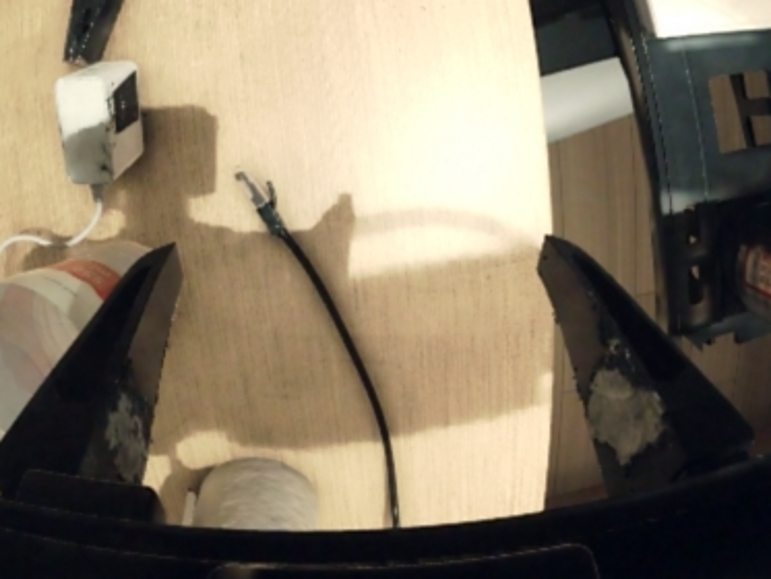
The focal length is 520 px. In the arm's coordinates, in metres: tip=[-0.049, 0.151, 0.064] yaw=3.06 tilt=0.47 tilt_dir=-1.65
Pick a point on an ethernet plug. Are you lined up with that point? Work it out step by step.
Ethernet plug: at (275, 222)
Where the gripper would land: (346, 200)
Gap right in the image ≈ -0.037 m
Gap up in the image ≈ -0.009 m
Image right, in the arm's axes = (cos(yaw), sin(yaw)) = (cos(3.06), sin(3.06)) = (-0.997, 0.082)
Image up, in the arm's axes = (-sin(yaw), cos(yaw)) = (-0.082, -0.997)
Move = gap right × image right + gap up × image up = -0.037 × (-0.997, 0.082) + (-0.009) × (-0.082, -0.997) = (0.038, 0.006) m
Target = tip + move = (-0.049, 0.151) + (0.038, 0.006) = (-0.011, 0.157) m
Distance to move = √(0.038² + 0.006²) = 0.038 m
Lined up (within 0.02 m)? 0.038 ≥ 0.02, so no
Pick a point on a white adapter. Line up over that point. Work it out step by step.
White adapter: at (96, 123)
Where the gripper would land: (346, 200)
Gap right in the image ≈ -0.118 m
Gap up in the image ≈ 0.046 m
Image right, in the arm's axes = (cos(yaw), sin(yaw)) = (cos(3.06), sin(3.06)) = (-0.997, 0.082)
Image up, in the arm's axes = (-sin(yaw), cos(yaw)) = (-0.082, -0.997)
Move = gap right × image right + gap up × image up = -0.118 × (-0.997, 0.082) + 0.046 × (-0.082, -0.997) = (0.114, -0.056) m
Target = tip + move = (-0.049, 0.151) + (0.114, -0.056) = (0.065, 0.095) m
Distance to move = √(0.114² + (-0.056)²) = 0.127 m
Lined up before moving (within 0.02 m)? 0.127 ≥ 0.02, so no
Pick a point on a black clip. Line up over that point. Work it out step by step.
Black clip: at (91, 42)
Where the gripper would land: (346, 200)
Gap right in the image ≈ -0.136 m
Gap up in the image ≈ 0.095 m
Image right, in the arm's axes = (cos(yaw), sin(yaw)) = (cos(3.06), sin(3.06)) = (-0.997, 0.082)
Image up, in the arm's axes = (-sin(yaw), cos(yaw)) = (-0.082, -0.997)
Move = gap right × image right + gap up × image up = -0.136 × (-0.997, 0.082) + 0.095 × (-0.082, -0.997) = (0.128, -0.106) m
Target = tip + move = (-0.049, 0.151) + (0.128, -0.106) = (0.079, 0.045) m
Distance to move = √(0.128² + (-0.106)²) = 0.166 m
Lined up before moving (within 0.02 m)? 0.166 ≥ 0.02, so no
